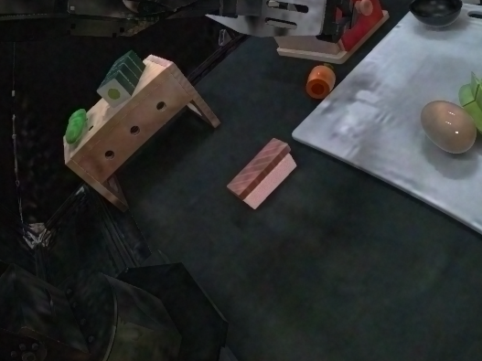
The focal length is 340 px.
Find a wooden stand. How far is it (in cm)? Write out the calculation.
Position in the image: (85, 151)
Opposite edges: (85, 181), (190, 84)
Size in the image = √((190 - 85)² + (181 - 84)²) = 143 px
True size ≈ 20.3 cm
Distance from the camera = focal length · true size / size in the image = 340 · 20.3 / 143 = 48.3 cm
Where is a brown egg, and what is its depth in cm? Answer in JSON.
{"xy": [444, 130], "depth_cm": 23.0}
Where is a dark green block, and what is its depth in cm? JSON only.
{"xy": [112, 91], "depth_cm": 42.6}
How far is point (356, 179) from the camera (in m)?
0.310
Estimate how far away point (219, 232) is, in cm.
37.5
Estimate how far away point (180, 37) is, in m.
0.613
